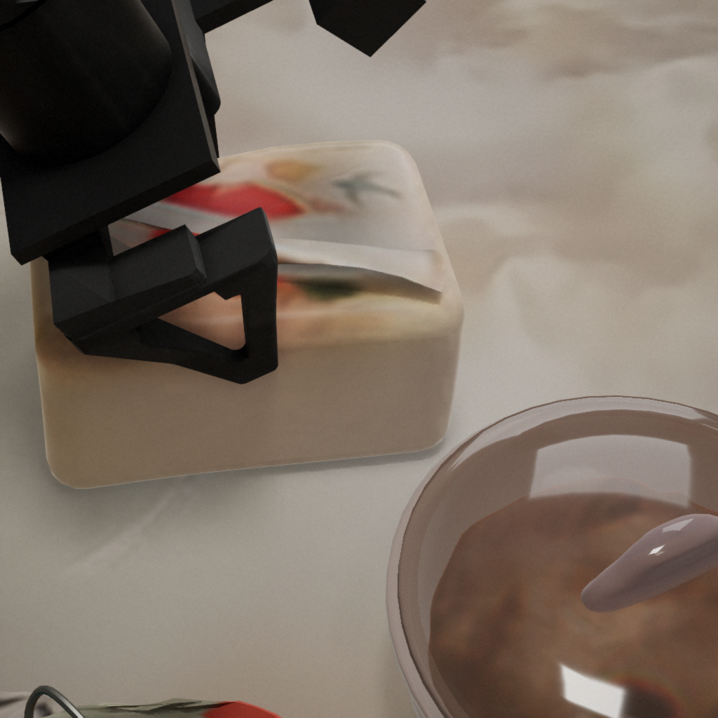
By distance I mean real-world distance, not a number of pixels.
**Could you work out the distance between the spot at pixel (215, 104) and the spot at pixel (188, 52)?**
~21 millimetres

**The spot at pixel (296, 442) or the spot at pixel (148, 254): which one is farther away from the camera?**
The more distant is the spot at pixel (296, 442).

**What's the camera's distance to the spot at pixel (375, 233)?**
Roughly 565 millimetres.

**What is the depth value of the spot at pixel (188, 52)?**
Roughly 497 millimetres.

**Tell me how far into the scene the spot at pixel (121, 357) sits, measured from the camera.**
Looks like 502 millimetres.

